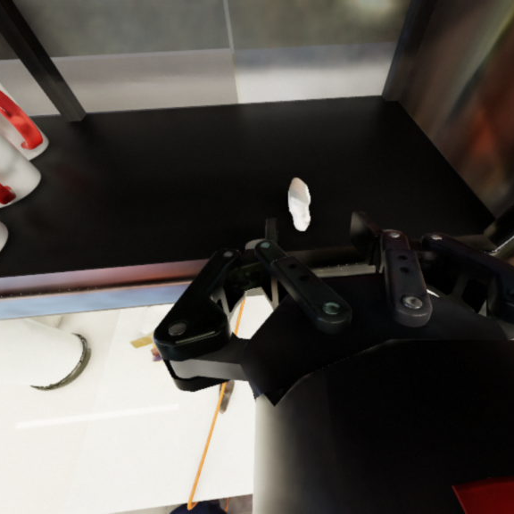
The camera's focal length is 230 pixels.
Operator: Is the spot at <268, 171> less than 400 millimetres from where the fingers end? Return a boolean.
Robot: true
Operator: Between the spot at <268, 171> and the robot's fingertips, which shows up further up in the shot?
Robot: the spot at <268, 171>
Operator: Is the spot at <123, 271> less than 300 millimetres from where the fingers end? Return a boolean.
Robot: true
